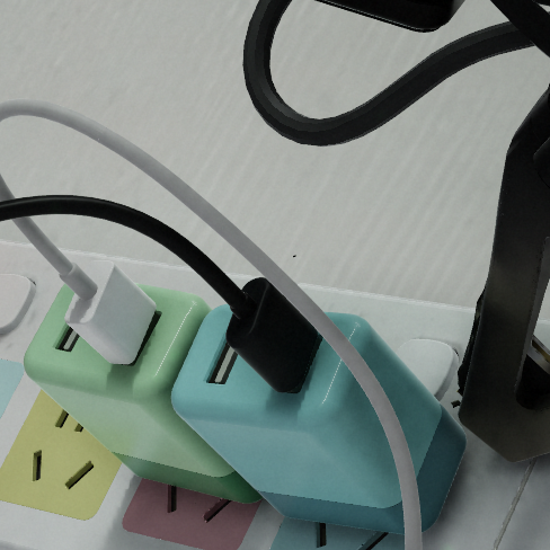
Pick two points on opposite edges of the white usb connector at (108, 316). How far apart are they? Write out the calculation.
Real span ≈ 1.5 cm
Edge pixels: (86, 341), (137, 286)
Span in the image = √((137 - 86)² + (341 - 286)²) = 75 px
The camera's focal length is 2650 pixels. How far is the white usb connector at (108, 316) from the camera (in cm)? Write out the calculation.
Distance = focal length · real span / span in the image = 2650 · 1.5 / 75 = 53.0 cm
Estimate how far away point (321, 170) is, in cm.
64.0
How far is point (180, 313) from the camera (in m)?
0.53
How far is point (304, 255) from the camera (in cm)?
62.8
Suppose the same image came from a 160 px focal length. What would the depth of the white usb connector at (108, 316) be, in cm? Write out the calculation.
Distance = focal length · real span / span in the image = 160 · 1.5 / 75 = 3.2 cm
